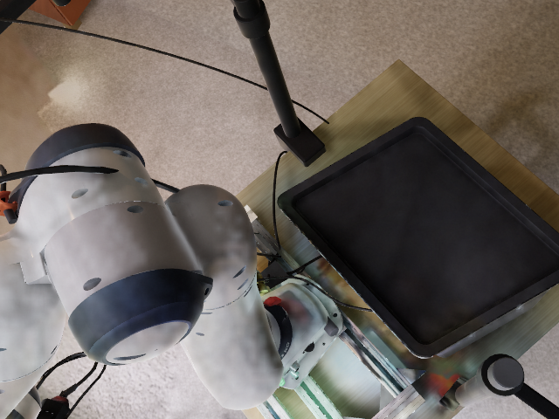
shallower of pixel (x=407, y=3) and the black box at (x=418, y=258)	The black box at (x=418, y=258).
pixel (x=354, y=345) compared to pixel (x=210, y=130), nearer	Pixel (x=354, y=345).
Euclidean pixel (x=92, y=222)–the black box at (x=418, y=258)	633mm.
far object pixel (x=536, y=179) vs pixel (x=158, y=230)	Pixel (x=536, y=179).
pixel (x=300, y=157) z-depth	1264mm.
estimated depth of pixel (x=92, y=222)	463mm.
